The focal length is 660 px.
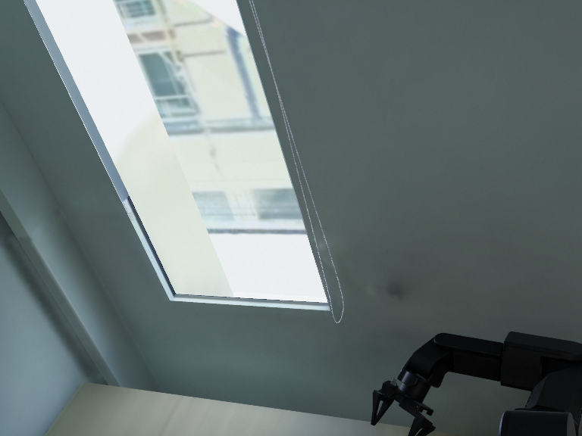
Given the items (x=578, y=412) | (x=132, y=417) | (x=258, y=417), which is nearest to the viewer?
(x=578, y=412)

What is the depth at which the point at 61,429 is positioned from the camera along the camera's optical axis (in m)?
1.944

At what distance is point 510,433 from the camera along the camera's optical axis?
1.060 m

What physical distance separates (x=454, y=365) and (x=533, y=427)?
0.435 m

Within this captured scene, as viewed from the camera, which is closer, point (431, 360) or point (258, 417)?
point (431, 360)

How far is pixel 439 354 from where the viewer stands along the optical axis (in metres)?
1.468

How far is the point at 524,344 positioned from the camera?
139.2cm

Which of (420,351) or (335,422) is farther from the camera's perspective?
(335,422)

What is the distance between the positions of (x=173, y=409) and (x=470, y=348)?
0.892m

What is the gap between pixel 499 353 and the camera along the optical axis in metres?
1.425

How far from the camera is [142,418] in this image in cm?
189.9

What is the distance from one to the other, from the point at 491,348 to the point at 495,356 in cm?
2.0

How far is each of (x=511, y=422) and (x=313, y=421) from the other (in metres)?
0.754

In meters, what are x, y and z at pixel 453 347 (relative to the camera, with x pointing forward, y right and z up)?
(1.467, 0.360, -0.288)

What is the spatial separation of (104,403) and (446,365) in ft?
3.489

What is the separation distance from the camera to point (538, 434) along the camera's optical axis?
3.415 ft

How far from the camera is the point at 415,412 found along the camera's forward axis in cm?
142.5

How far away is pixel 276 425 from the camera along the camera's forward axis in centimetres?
175.6

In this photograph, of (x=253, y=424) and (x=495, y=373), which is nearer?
(x=495, y=373)

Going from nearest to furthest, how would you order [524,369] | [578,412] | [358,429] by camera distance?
[578,412], [524,369], [358,429]

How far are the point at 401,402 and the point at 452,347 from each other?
0.544ft

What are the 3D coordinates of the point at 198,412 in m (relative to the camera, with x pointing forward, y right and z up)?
(1.861, -0.261, -0.548)

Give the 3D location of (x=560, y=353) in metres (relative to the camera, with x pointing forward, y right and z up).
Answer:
(1.359, 0.553, -0.279)
